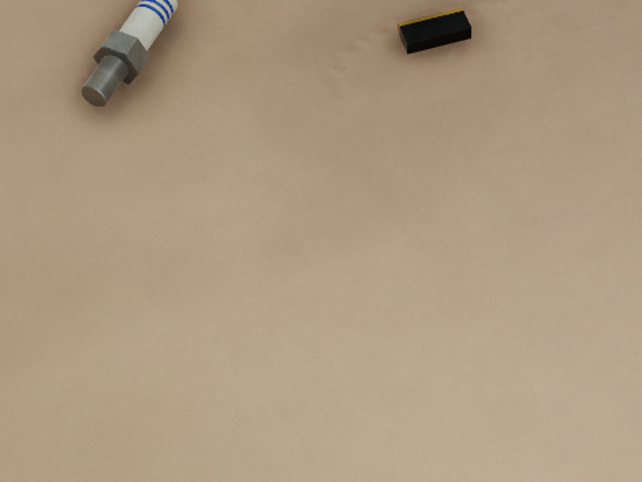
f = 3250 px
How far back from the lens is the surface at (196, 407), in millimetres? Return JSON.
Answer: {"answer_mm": 1054}
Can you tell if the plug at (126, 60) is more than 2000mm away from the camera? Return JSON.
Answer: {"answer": false}
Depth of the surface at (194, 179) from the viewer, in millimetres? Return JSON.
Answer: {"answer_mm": 1113}
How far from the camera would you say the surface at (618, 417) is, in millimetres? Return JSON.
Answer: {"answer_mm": 1047}
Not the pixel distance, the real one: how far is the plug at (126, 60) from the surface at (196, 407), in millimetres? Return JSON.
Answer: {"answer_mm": 141}
